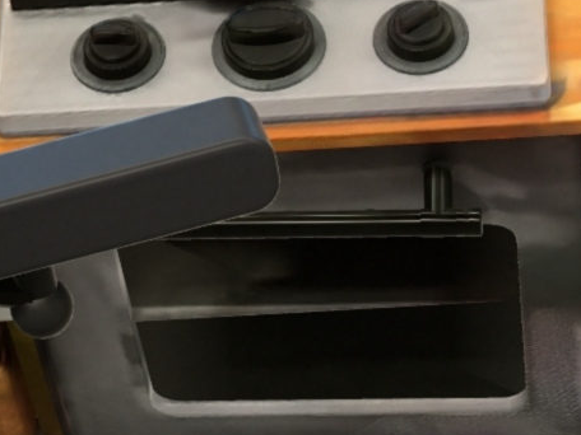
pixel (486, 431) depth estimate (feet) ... 6
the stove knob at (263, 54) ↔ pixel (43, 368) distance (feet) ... 1
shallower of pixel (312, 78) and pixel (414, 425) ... pixel (312, 78)
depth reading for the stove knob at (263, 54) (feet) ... 5
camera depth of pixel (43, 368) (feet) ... 6
